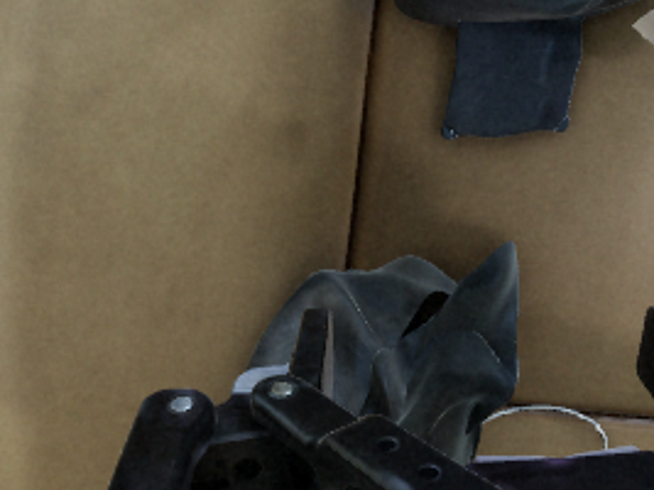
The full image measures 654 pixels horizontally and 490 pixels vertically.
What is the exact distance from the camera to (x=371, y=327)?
417mm

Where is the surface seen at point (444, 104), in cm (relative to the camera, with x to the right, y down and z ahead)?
(11.4, -13.8, 58.5)

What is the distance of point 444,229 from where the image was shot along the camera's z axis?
0.60 metres

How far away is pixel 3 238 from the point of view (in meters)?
0.23

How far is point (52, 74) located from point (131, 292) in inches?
4.39

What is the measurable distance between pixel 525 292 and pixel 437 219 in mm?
116

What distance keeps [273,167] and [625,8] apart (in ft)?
1.30

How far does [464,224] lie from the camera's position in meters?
0.60

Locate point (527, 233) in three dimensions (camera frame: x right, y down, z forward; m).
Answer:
(0.196, -0.011, 0.583)

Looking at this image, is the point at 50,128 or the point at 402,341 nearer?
the point at 50,128

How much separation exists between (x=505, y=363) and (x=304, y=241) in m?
0.20

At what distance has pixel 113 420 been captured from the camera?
0.966ft

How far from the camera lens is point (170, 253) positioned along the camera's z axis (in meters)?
0.31

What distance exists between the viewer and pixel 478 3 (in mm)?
447

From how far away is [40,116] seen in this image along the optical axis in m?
0.24

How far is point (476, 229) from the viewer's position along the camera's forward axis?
0.60 m

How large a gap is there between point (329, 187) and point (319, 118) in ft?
0.20

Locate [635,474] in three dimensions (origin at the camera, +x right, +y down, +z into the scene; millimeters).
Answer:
(49, 38, 87)

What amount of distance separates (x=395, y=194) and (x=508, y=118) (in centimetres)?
13.6
